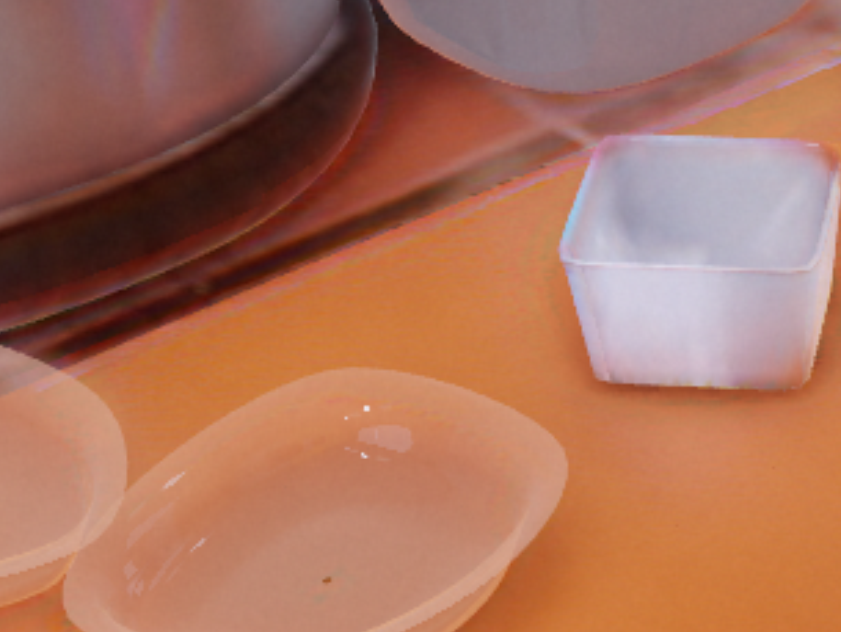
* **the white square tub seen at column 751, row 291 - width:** 8.6 cm.
